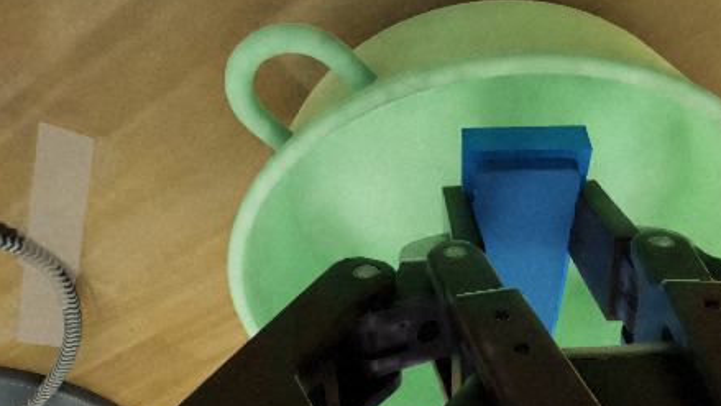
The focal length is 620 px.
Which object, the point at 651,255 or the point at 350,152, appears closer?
the point at 651,255

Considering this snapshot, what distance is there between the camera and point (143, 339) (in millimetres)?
290

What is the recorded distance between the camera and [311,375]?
0.100m

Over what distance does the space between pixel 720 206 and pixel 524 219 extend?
0.227 feet

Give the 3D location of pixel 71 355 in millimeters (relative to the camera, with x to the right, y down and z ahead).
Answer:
(-120, 64, 271)

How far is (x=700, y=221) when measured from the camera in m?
0.192

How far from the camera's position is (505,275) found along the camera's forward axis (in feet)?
0.576

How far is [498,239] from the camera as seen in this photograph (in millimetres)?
165

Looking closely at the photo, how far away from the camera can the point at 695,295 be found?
0.096 m

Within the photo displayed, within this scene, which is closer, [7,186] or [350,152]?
[350,152]

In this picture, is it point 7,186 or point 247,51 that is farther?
point 7,186

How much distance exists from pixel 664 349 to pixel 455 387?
36mm

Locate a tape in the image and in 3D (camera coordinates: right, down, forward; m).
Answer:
[38, 316], at (-0.137, 0.049, 0.279)

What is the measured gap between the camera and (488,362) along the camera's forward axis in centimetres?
8.6

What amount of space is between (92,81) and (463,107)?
11.5cm

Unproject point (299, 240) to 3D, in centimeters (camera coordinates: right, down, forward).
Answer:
(-2.1, 1.3, 21.9)

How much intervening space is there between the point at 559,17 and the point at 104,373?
268mm

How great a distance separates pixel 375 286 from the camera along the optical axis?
0.115 meters
